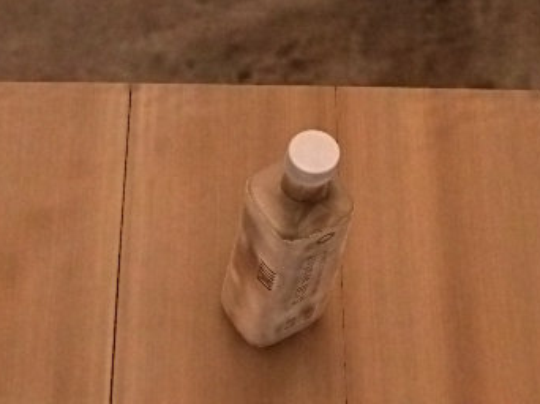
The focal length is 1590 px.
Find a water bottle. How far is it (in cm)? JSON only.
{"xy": [300, 267], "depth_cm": 97.8}
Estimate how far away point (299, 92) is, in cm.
119.5
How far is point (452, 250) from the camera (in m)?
1.13
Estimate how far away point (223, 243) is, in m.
1.11
